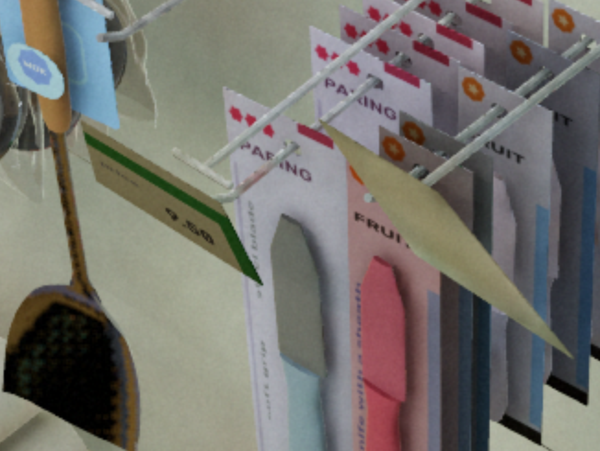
Question: Please tell me whether the surface at (x=131, y=398) or the surface at (x=497, y=104) is farther from the camera.
Answer: the surface at (x=131, y=398)

Question: Please tell me whether the blue carded spatula at pixel (x=69, y=380) or the surface at (x=227, y=260) is farther from the camera.
Answer: the blue carded spatula at pixel (x=69, y=380)

Question: What is the distance between the surface at (x=576, y=168) and the blue carded spatula at pixel (x=69, y=380), measured point to point?
Answer: 0.45 meters

Question: Could you estimate how far the surface at (x=289, y=431) is from the camera?
Answer: 2.18 meters

Question: Please report the distance between the lens and the surface at (x=254, y=286).
Answer: 2.14 meters

Question: What distance separates the surface at (x=288, y=407) from the camera?
Answer: 2.17 meters

Question: I'd like to know the distance between the surface at (x=289, y=431) and the surface at (x=497, y=104).
Answer: 0.23 meters

